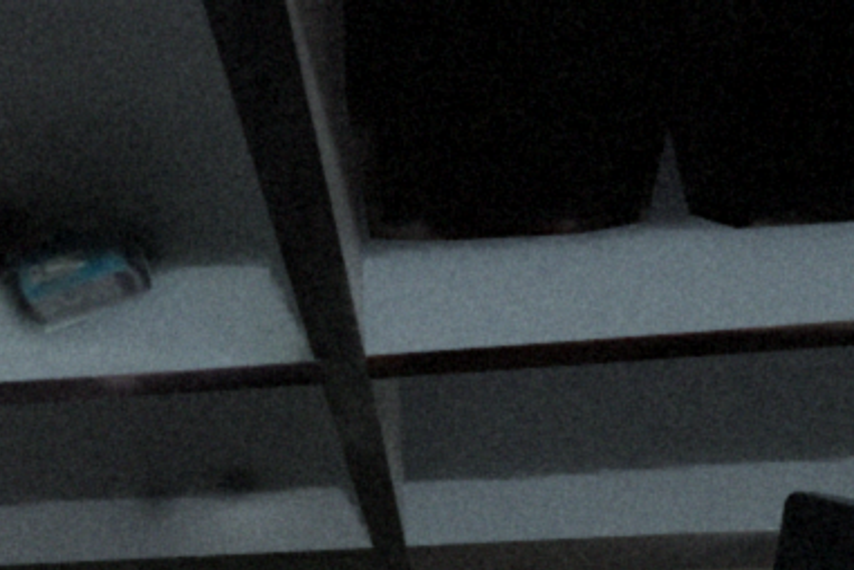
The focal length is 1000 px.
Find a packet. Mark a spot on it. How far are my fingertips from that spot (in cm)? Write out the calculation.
Where the fingertips would meet: pixel (358, 559), depth ≈ 10.7 cm
Packet: pixel (110, 265), depth ≈ 53.4 cm
Ahead = object depth - fingertip depth = 53.4 - 10.7 = 42.7 cm
Right of the fingertips ≈ -11.2 cm
Down from the fingertips ≈ -5.6 cm
Straight-line distance = √(ahead² + right² + down²) = √(42.7² + (-11.2)² + (-5.6)²) = 44.5 cm
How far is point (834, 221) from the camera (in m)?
0.505
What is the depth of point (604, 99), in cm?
44.0
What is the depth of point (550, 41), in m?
0.449
